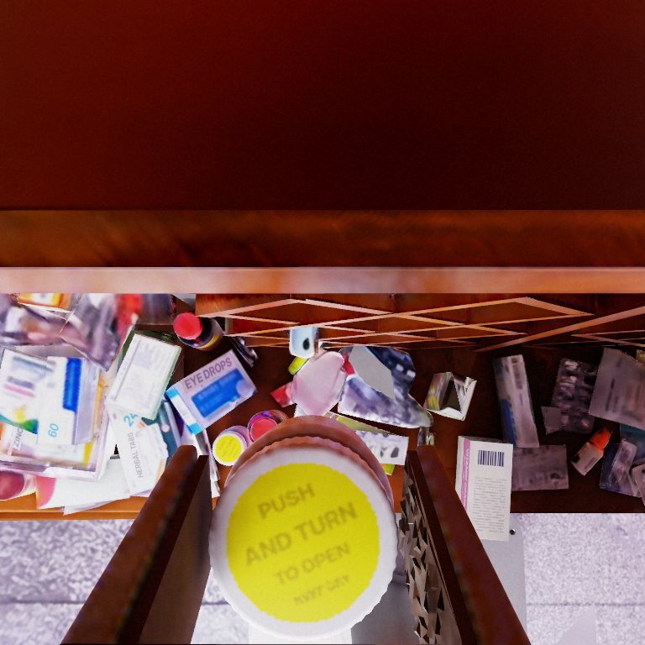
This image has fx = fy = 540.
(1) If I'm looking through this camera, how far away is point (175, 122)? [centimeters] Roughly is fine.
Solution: The depth is 14 cm.
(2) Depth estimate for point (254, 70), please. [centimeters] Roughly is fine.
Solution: About 15 cm.
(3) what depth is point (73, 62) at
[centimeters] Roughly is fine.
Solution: 15 cm.
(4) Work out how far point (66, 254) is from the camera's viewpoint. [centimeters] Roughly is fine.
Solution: I'd say 14 cm.
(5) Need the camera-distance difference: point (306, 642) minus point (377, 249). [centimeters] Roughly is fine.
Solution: Approximately 97 cm.
